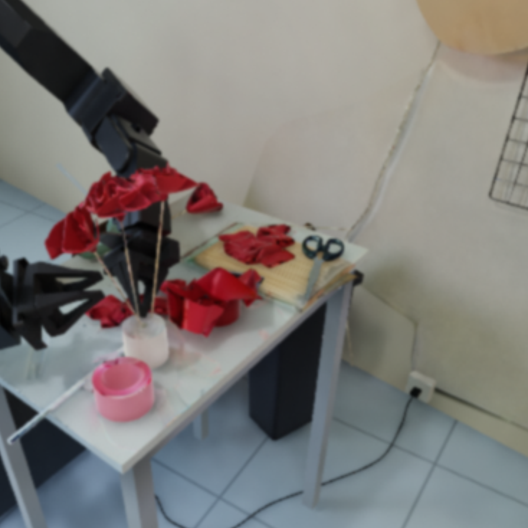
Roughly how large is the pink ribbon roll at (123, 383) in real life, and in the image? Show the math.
True size ≈ 8.3 cm
Edge pixels: (123, 357), (123, 421)
Size in pixels = 421 − 357 = 64 px
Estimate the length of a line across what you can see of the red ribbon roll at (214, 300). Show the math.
True size ≈ 12.9 cm
Edge pixels: (168, 316), (255, 287)
Size in pixels = √((255 − 168)² + (316 − 287)²) = 92 px
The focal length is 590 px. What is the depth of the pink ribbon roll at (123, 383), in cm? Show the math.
Distance from the camera = focal length × true size / size in pixels = 590 × 8.3 / 64 = 76.5 cm
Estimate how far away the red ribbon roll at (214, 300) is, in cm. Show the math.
Distance from the camera = focal length × true size / size in pixels = 590 × 12.9 / 92 = 82.7 cm
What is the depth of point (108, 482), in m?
1.525
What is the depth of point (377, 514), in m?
1.423
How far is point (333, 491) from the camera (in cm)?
147.9
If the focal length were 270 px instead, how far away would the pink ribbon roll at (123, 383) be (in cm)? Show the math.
Distance from the camera = focal length × true size / size in pixels = 270 × 8.3 / 64 = 35.0 cm
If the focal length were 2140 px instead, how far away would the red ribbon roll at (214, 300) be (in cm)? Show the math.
Distance from the camera = focal length × true size / size in pixels = 2140 × 12.9 / 92 = 300.1 cm
